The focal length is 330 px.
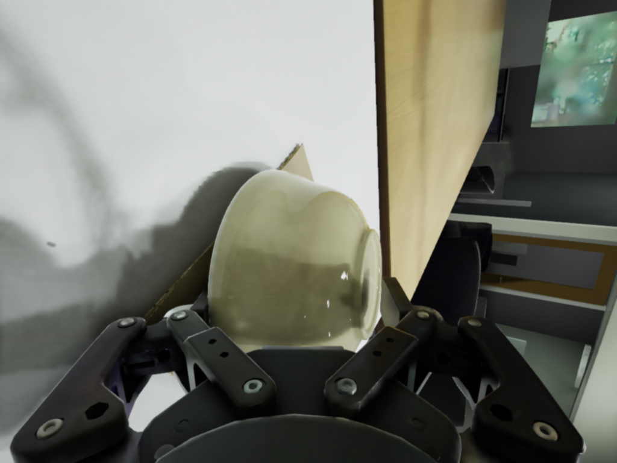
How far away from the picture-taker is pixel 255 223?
152 millimetres

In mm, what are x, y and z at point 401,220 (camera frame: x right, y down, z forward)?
(146, -16, 510)

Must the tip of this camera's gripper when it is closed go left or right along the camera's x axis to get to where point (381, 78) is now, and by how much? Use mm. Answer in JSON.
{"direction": "right", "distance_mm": 87}

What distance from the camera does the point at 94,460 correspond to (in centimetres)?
8.3

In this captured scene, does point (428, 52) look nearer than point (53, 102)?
No

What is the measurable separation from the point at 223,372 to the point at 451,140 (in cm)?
86.5

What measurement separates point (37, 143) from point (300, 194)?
10.5 centimetres

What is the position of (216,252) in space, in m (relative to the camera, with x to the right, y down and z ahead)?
(-0.042, 0.009, 0.148)

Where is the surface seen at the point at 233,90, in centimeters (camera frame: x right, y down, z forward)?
(-4.2, -7.9, 18.2)

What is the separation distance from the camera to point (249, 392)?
89 mm

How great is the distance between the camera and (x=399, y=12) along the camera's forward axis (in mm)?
388

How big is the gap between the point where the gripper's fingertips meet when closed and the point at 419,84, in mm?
435

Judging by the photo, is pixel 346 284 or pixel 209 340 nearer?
pixel 209 340

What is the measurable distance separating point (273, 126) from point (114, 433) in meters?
0.181

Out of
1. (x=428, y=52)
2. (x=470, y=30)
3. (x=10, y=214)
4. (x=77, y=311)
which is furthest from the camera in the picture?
(x=470, y=30)

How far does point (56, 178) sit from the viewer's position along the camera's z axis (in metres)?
0.116

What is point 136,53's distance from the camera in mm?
134

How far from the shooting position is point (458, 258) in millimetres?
1203

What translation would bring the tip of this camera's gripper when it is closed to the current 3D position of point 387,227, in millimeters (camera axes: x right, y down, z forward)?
(115, -37, 271)

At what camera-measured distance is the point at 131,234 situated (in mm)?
141

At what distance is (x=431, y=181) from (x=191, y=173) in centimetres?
60.0

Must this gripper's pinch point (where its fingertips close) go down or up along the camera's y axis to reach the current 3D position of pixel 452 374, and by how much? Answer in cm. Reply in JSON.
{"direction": "down", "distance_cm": 2.6}

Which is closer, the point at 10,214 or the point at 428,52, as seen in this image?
the point at 10,214

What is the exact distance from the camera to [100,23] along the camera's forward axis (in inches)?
4.80

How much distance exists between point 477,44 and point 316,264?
1183 mm

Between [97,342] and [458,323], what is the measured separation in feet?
0.444

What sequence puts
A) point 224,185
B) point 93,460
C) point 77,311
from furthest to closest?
point 224,185
point 77,311
point 93,460
